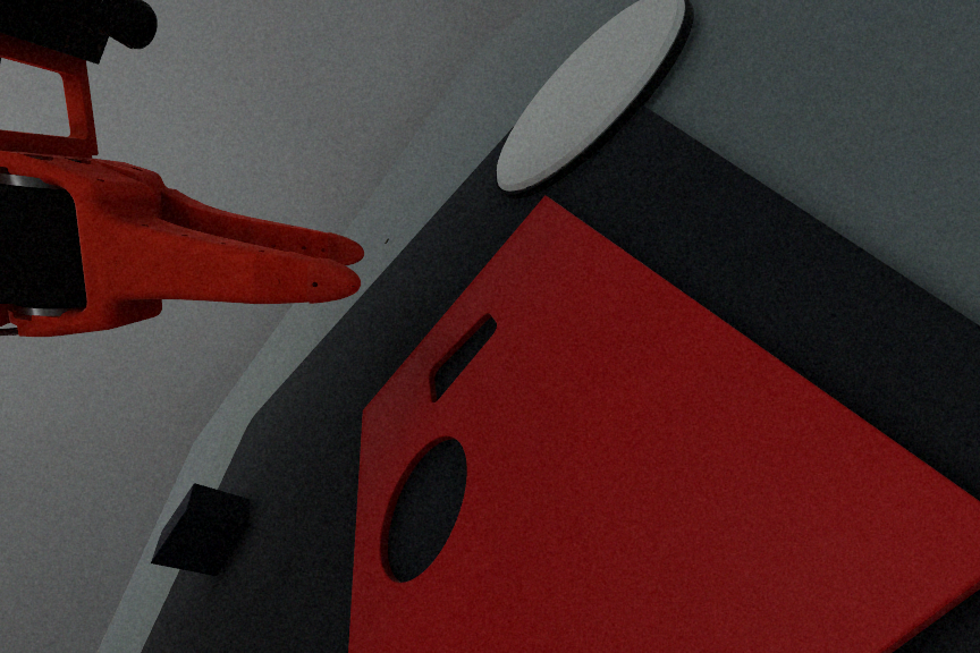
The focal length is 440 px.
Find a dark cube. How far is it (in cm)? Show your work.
Location: (203, 515)
Edge pixels: (169, 520), (238, 543)
Size in pixels = sqrt((238 - 169)^2 + (543 - 520)^2) = 73 px
Real size ≈ 3.7 cm
Depth = focal length * real size / size in pixels = 440 * 3.7 / 73 = 22.3 cm
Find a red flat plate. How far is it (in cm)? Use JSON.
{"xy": [750, 498], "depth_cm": 6.2}
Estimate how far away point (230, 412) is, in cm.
52.5
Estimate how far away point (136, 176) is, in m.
0.139
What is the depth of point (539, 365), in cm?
11.4
